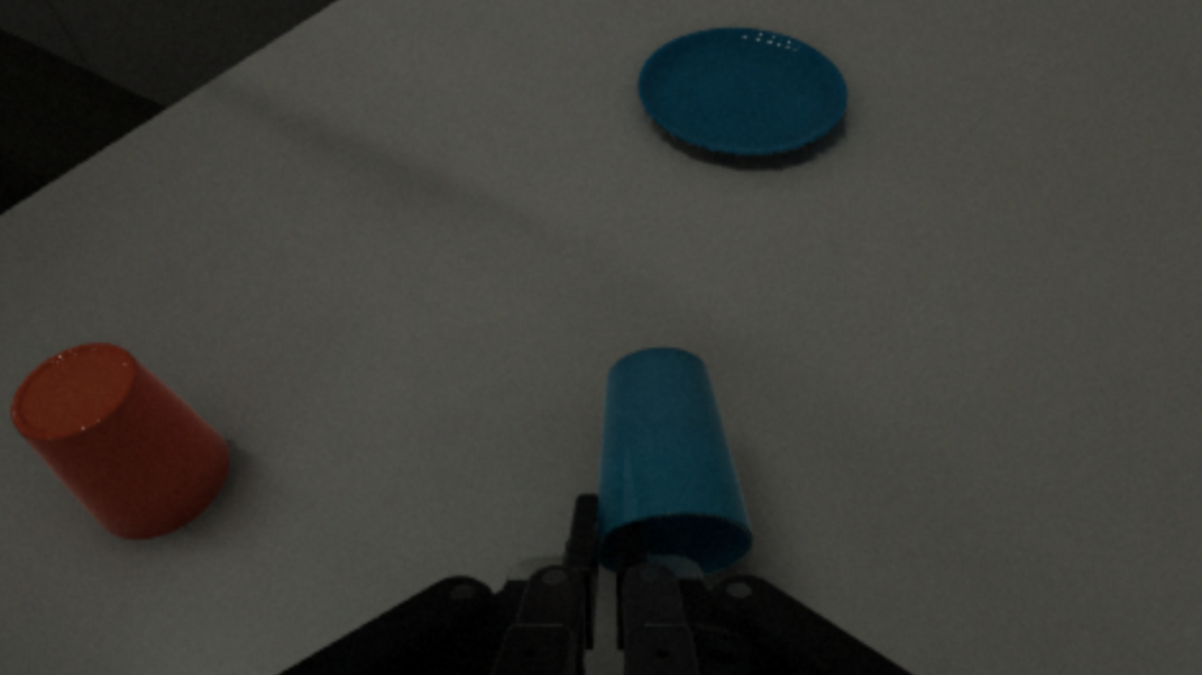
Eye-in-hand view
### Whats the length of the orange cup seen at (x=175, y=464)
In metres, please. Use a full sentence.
Taking its longest dimension, the orange cup seen at (x=175, y=464) measures about 0.063 metres.

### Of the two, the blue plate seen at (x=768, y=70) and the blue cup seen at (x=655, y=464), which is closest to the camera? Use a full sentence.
Between the blue plate seen at (x=768, y=70) and the blue cup seen at (x=655, y=464), the lens is nearest to the blue cup.

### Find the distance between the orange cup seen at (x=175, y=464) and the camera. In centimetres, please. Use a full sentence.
Along the camera's viewing axis, the orange cup seen at (x=175, y=464) is 23.1 centimetres out.

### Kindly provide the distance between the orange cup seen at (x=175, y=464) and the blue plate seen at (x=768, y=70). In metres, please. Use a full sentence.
Taking depth into account, the orange cup seen at (x=175, y=464) and the blue plate seen at (x=768, y=70) are 0.302 metres apart.

